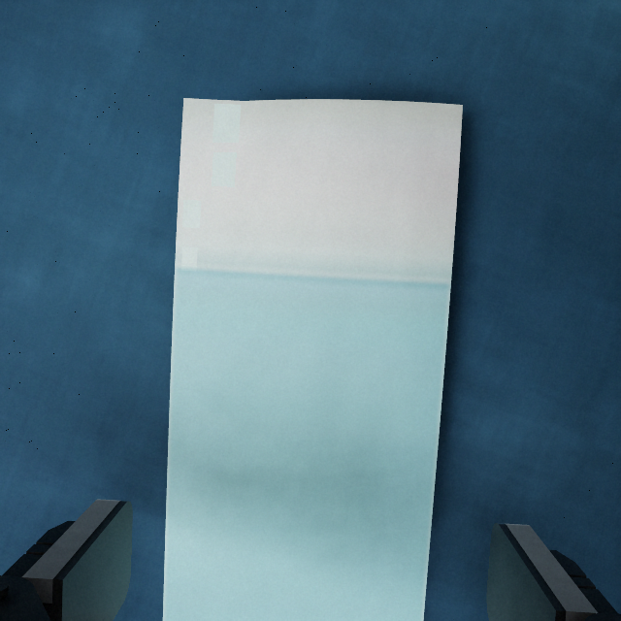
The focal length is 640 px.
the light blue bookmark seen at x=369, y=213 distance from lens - 0.151 metres
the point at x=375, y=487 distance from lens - 0.162 metres
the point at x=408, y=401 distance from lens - 0.158 metres
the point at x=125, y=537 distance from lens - 0.135 metres
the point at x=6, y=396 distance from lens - 0.165 metres
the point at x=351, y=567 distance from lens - 0.165 metres
